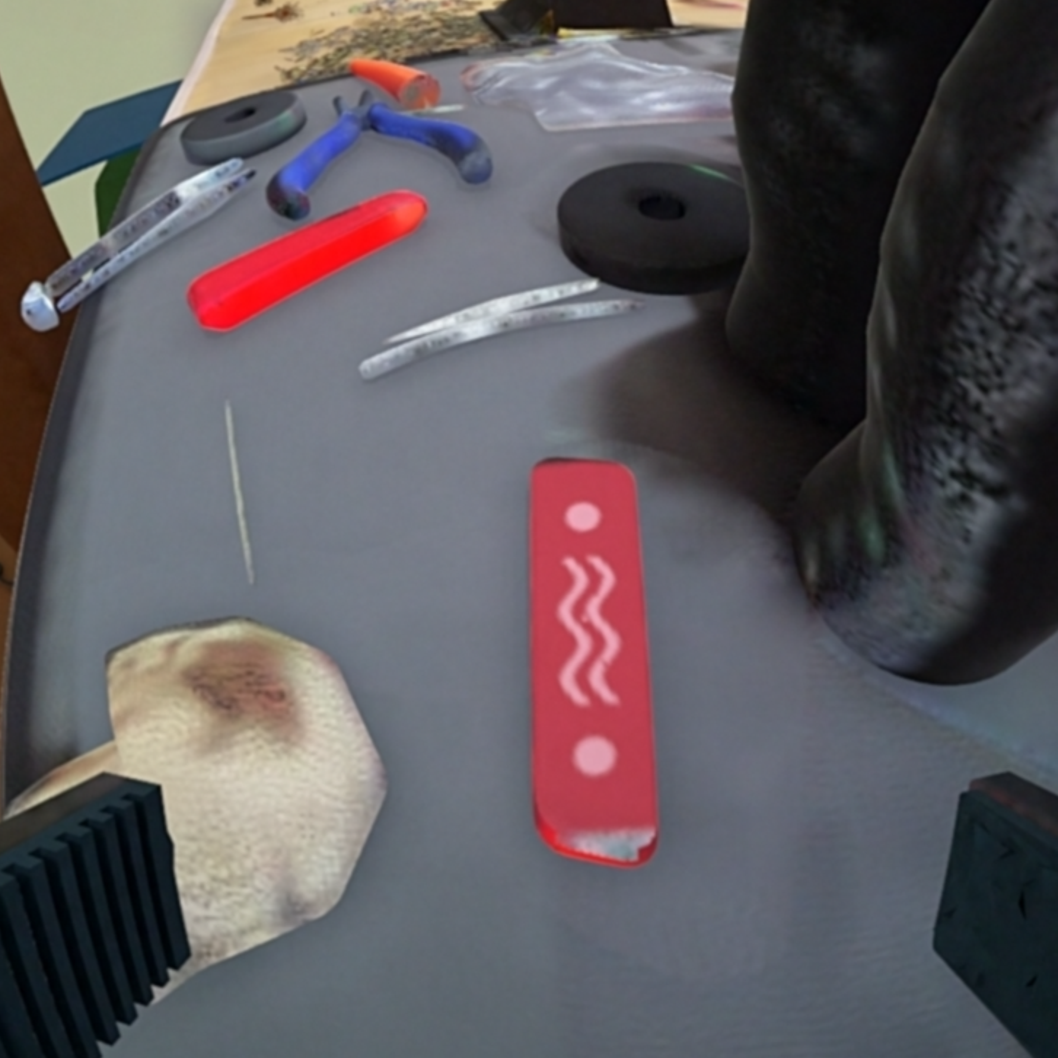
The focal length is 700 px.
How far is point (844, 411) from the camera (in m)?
0.154
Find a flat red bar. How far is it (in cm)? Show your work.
Location: (606, 684)
Endpoints: (530, 662), (648, 660)
Apparent span = √((648 − 530)² + (662 − 660)²) = 118 px
Actual span ≈ 2.0 cm
Depth = focal length × actual span ÷ apparent span = 700 × 2.0 ÷ 118 = 11.9 cm
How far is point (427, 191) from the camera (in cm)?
24.1
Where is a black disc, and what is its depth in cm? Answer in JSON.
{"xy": [672, 203], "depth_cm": 21.1}
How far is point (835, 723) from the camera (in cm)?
11.2
